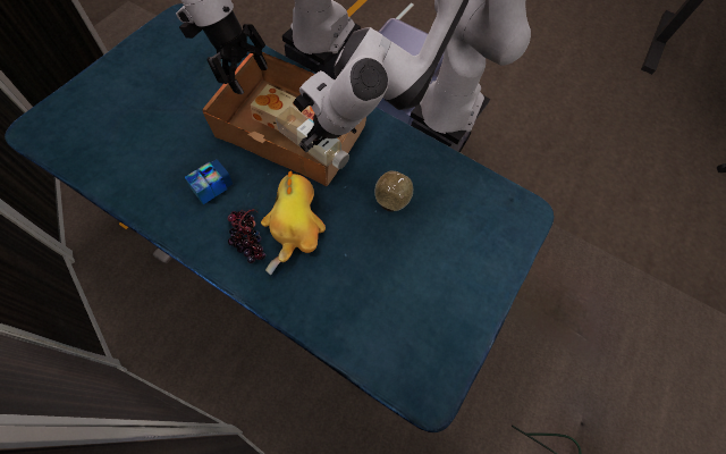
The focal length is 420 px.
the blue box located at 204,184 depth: 42 in.
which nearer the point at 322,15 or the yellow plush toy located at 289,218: The yellow plush toy located at 289,218.
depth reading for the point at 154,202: 43 in.
